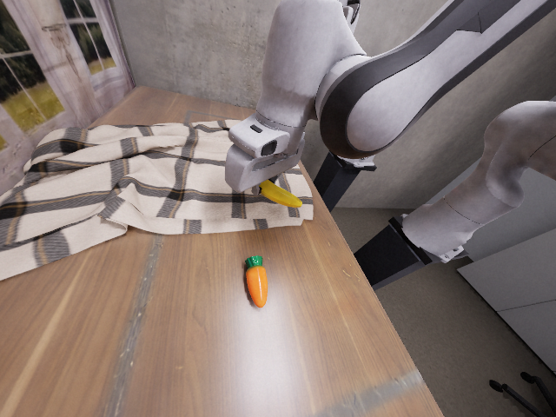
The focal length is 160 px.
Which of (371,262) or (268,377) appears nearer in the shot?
(268,377)

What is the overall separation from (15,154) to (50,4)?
40.3cm

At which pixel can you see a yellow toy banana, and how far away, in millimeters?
(268, 188), 367 millimeters

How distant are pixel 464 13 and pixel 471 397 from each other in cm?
195.3

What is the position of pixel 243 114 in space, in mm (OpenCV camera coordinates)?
(-199, -546, 952)

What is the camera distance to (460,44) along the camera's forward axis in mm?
136

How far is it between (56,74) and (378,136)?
80.0 cm

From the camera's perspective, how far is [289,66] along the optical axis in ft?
0.661

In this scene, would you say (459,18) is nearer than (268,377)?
Yes

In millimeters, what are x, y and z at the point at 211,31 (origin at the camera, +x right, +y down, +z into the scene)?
(-315, -837, 778)

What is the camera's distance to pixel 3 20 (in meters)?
0.329

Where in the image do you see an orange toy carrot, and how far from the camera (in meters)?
[261, 290], 0.292 meters

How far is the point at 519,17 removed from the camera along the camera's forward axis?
0.426ft

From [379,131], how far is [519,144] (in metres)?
0.449

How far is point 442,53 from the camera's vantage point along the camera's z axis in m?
0.139

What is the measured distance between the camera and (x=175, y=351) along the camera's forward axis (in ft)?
0.782

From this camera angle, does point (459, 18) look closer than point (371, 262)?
Yes

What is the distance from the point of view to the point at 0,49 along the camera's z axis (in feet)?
1.078

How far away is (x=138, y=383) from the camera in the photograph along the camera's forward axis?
0.211m
